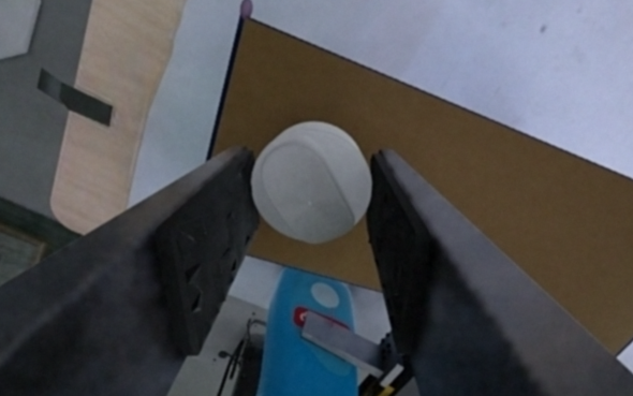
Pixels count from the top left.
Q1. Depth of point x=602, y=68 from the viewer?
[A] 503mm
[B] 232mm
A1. [B] 232mm

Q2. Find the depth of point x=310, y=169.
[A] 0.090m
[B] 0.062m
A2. [B] 0.062m

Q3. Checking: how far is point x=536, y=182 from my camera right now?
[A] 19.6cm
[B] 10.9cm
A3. [B] 10.9cm

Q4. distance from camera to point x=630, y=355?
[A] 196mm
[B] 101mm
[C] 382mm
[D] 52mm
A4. [C] 382mm

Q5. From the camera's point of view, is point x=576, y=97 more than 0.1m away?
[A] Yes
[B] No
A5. [A] Yes

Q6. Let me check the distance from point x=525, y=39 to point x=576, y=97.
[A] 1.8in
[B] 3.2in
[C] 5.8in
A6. [B] 3.2in

